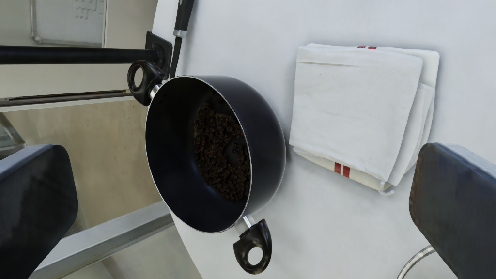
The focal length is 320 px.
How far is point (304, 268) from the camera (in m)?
0.512
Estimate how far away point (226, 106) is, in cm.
55.6
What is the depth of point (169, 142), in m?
0.594
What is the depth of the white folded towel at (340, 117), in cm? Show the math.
Physical size ≈ 16.9 cm
Edges: (292, 113), (430, 125)
Size in the image = √((430 - 292)² + (125 - 113)²) = 139 px
Distance = focal length × physical size / size in the image = 320 × 16.9 / 139 = 38.9 cm
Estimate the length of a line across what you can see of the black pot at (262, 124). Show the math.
Physical size ≈ 31.7 cm
Edges: (196, 75), (247, 272)
Size in the image = √((247 - 196)² + (272 - 75)²) = 203 px
